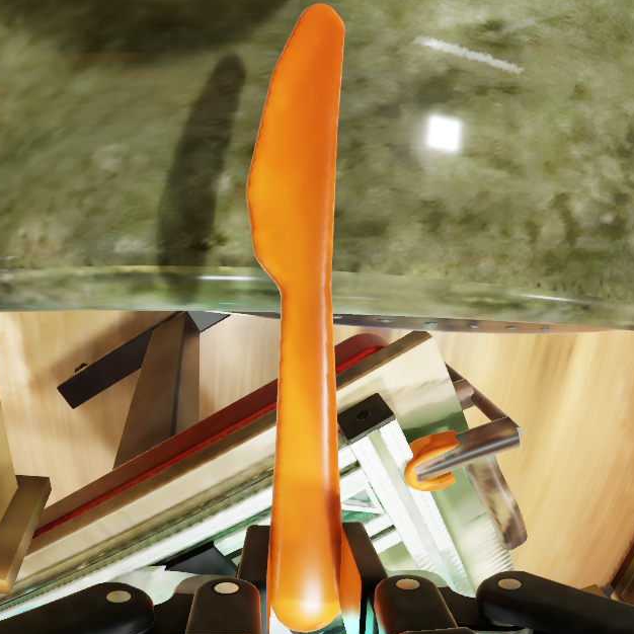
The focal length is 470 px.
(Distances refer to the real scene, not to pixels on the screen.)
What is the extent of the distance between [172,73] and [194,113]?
17 millimetres

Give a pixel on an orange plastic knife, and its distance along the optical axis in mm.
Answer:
(307, 498), 108 mm

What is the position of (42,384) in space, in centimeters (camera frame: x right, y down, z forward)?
(-68.9, 15.6, 103.8)

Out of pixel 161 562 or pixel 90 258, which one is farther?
pixel 161 562

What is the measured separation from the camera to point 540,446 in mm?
1448

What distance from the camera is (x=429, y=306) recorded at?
0.189 meters

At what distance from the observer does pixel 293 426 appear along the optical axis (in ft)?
0.360

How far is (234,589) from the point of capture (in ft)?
0.236

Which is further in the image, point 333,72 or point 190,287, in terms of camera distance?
point 190,287

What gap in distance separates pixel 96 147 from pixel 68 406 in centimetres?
111.7

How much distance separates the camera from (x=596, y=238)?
0.195 m

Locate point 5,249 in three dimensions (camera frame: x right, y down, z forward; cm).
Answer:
(-11.0, -2.7, 14.3)

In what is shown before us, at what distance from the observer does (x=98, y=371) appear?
0.908m

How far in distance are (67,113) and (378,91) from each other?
0.356 feet

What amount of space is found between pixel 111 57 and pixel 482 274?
0.530 feet

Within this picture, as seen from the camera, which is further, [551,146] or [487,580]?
[551,146]

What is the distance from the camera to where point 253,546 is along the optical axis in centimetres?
9.9

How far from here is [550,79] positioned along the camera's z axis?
16.9 cm
